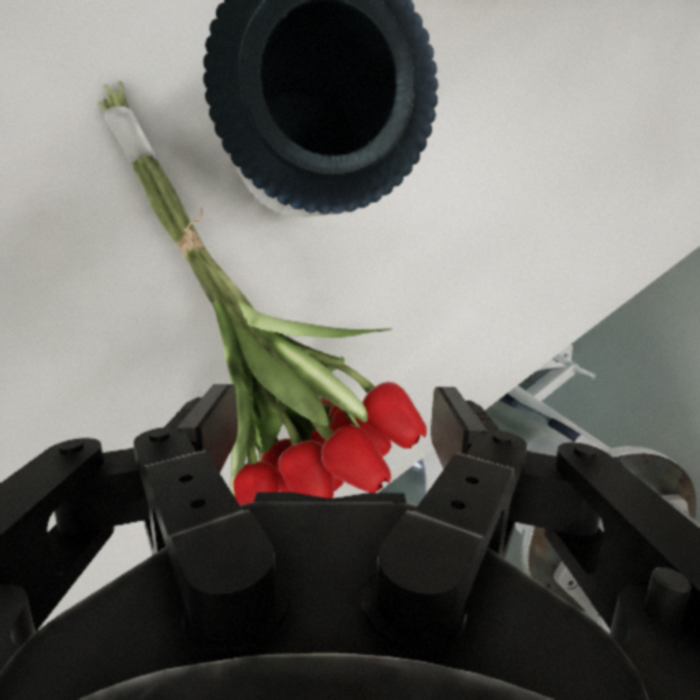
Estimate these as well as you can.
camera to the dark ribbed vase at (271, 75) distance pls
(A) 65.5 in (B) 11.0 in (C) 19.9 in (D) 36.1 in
(B) 11.0 in
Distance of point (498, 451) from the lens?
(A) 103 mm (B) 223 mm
(A) 103 mm
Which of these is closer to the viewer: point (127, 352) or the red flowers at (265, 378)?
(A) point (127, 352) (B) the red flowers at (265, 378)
(B) the red flowers at (265, 378)
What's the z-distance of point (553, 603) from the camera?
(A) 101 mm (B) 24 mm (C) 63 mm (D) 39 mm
(C) 63 mm
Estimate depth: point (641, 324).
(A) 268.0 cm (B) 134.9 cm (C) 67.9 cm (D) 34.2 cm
(B) 134.9 cm
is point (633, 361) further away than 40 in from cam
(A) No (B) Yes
(B) Yes
